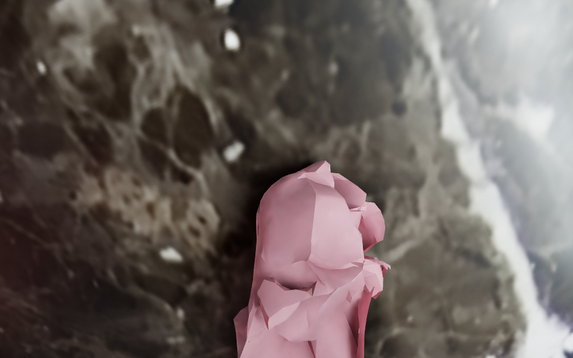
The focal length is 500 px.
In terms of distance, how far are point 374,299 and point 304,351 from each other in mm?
28

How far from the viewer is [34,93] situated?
0.316 feet

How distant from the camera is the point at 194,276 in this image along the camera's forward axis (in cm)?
11.0

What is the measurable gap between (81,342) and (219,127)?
6.1cm

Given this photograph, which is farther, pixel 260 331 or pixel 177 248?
pixel 177 248

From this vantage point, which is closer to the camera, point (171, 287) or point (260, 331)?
point (260, 331)

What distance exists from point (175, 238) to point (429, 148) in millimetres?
56

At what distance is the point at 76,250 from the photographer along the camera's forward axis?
0.353 ft

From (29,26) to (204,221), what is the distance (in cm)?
4.9

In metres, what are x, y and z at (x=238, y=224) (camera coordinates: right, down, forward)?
(-0.010, 0.009, 0.106)

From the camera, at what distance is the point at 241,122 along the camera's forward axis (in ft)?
0.322

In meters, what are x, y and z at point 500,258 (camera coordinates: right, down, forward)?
(0.047, 0.017, 0.109)

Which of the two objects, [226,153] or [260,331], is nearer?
[260,331]

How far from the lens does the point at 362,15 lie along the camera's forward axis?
9.1 cm

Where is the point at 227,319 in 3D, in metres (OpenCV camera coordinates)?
(-0.013, 0.032, 0.114)

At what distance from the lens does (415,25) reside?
0.092 meters

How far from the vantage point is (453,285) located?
0.111m

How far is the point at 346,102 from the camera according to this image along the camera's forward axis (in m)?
0.097

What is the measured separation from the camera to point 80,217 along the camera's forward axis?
0.345 ft

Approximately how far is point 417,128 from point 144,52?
0.177ft
